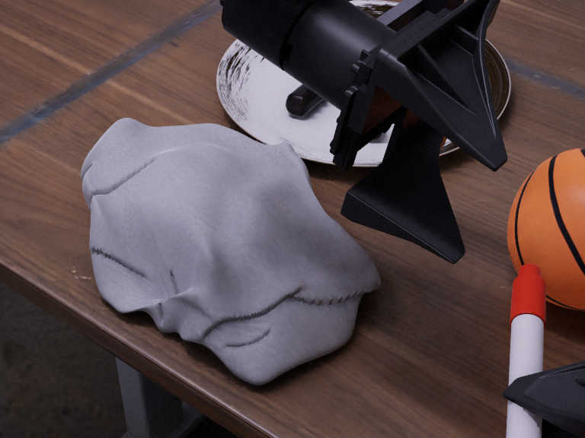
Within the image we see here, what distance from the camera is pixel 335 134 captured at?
656 millimetres

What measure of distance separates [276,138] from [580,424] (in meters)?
0.508

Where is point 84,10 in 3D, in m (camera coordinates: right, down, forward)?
(-0.206, -0.208, 1.136)

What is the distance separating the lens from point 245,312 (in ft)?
2.522

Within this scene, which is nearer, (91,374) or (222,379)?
(222,379)

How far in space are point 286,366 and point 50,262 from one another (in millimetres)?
215

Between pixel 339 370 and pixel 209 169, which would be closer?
pixel 339 370

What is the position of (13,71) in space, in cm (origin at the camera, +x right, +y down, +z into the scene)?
(-25.8, -13.7, 105.7)

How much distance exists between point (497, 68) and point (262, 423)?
0.438 m

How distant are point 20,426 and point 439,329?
1189 mm

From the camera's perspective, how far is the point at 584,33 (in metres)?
1.100

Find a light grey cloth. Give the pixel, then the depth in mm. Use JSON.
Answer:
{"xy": [241, 276], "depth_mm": 771}

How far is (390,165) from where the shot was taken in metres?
0.696

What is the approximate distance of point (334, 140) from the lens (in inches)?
25.95

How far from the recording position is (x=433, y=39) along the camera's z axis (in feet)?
2.049

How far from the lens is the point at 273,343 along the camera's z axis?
2.509 ft

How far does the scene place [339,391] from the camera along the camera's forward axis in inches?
30.36

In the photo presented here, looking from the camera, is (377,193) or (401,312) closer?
(377,193)
